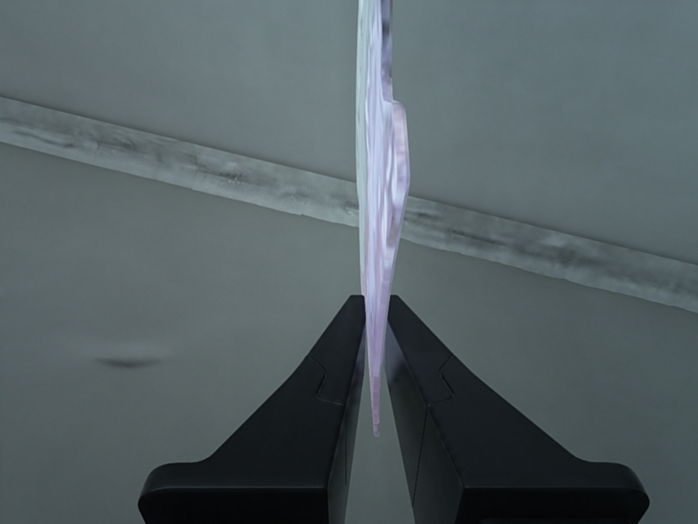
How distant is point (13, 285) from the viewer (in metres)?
0.304

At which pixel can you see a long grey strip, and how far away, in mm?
[509,244], 320 mm

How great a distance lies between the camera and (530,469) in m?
0.082

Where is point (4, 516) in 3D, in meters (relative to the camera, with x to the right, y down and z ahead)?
(-0.154, 0.114, 0.244)

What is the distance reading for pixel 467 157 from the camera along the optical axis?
279 mm

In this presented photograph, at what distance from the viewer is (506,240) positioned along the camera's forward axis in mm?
319

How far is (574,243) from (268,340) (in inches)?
7.02

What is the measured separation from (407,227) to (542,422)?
13.0 cm

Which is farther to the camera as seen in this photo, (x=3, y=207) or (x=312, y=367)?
(x=3, y=207)

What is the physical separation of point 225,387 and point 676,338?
24.3 cm

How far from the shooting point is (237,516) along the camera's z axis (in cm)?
8.4

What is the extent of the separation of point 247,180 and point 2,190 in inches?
5.95

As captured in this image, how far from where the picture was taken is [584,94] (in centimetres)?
23.0

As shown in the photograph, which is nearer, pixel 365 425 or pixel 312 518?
pixel 312 518

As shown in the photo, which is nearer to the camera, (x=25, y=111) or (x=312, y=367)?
(x=312, y=367)

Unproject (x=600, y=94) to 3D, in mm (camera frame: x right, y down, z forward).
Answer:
(105, -70, 228)

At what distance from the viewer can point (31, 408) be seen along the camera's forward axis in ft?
0.883

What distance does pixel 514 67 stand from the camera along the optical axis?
8.98 inches
